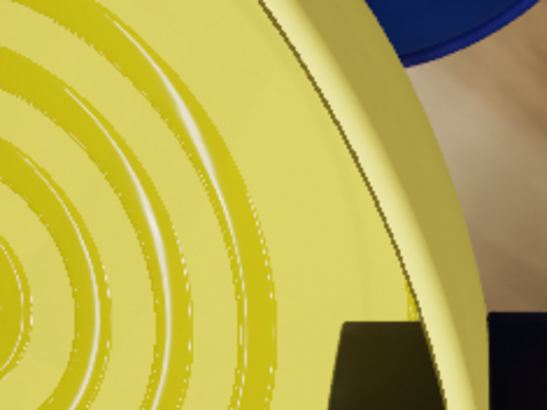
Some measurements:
1. Depth reading at the spot at x=513, y=50 in mm?
298 millimetres.
2. Find the distance between the spot at x=536, y=329 and the camera. Measure in mm.
106 millimetres.
3. What's the camera's distance to the spot at x=471, y=143 in mm?
305 millimetres.
4. Depth-wise, the spot at x=524, y=397 or the spot at x=545, y=255: which comes first?
The spot at x=524, y=397.
5. What's the as-the-crow-flies distance from the spot at x=545, y=255 to the spot at x=513, y=50 in mm?
38 millimetres.
6. Can you measure the spot at x=520, y=78 to the spot at x=524, y=397 in mm?
207 millimetres.
7. How far would I have to move to get from the spot at x=517, y=150 to the spot at x=536, y=329 in a straight line in mm?
199 millimetres.
